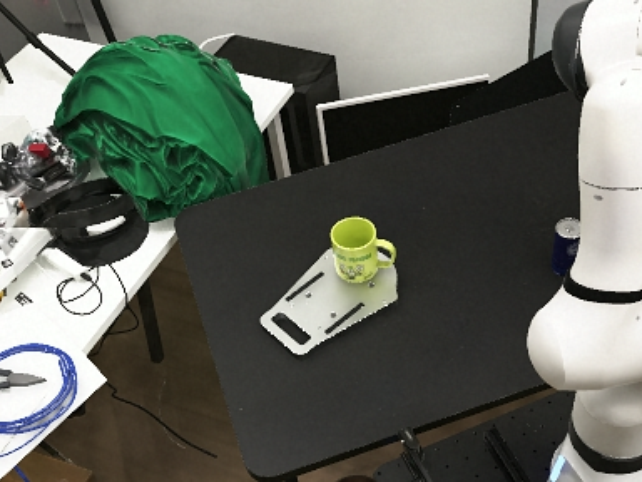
Does the pliers at 7,384 lie beyond 0.9 meters of the camera? Reply YES or NO. YES
Does the silver metal plate at 326,310 lie farther from the camera than the point at 171,437? Reply YES or NO. NO
Which is closest to the camera between the point at 408,424 and the green cloth at 151,92? Reply in plain English. Of the green cloth at 151,92 and the point at 408,424, the one nearer the lens is the point at 408,424.
How far away does the yellow-green mug at 358,233 sit from the point where this was shot? Reply in plain English. From the viewpoint of this photo, the yellow-green mug at 358,233 is 1.7 meters away.
